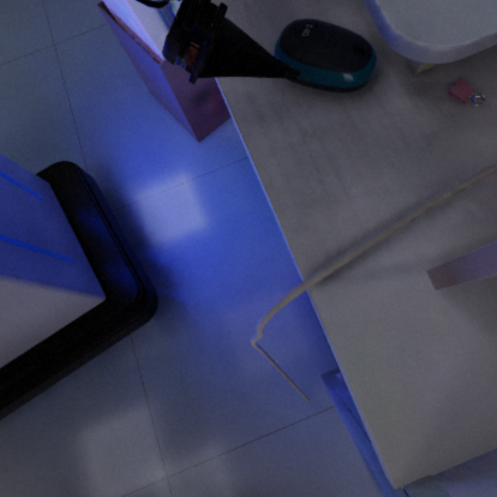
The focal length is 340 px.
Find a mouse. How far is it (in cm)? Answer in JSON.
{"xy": [319, 65], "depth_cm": 29.2}
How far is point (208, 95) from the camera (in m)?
1.041
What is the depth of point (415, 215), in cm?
23.7
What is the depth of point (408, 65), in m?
0.319
